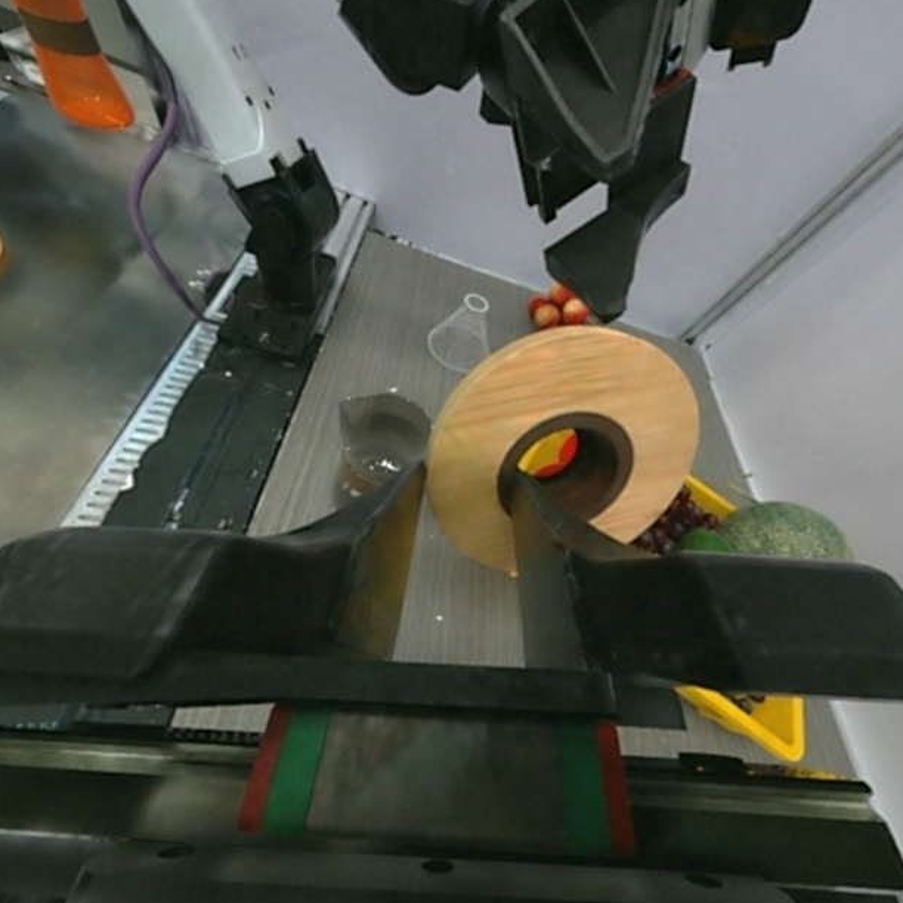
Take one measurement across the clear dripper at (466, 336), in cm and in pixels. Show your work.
Actual size ≈ 8.5 cm
Opposite edges: (440, 363), (484, 319)
Size in the image = √((484 − 440)² + (363 − 319)²) = 62 px
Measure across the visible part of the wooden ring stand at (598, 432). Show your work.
Actual size ≈ 11.5 cm
Opposite edges: (425, 477), (697, 408)
Size in the image = √((697 − 425)² + (477 − 408)²) = 281 px
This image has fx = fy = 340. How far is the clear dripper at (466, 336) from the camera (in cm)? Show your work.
Depth = focal length × actual size ÷ size in the image = 340 × 8.5 ÷ 62 = 46.6 cm
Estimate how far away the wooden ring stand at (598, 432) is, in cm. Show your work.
Depth = focal length × actual size ÷ size in the image = 340 × 11.5 ÷ 281 = 13.9 cm
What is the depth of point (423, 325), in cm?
51.8
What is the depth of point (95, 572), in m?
0.032
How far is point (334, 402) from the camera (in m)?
0.411
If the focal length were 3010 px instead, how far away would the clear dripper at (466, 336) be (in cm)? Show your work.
Depth = focal length × actual size ÷ size in the image = 3010 × 8.5 ÷ 62 = 412.7 cm
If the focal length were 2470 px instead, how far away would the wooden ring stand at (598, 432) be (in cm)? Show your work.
Depth = focal length × actual size ÷ size in the image = 2470 × 11.5 ÷ 281 = 101.1 cm
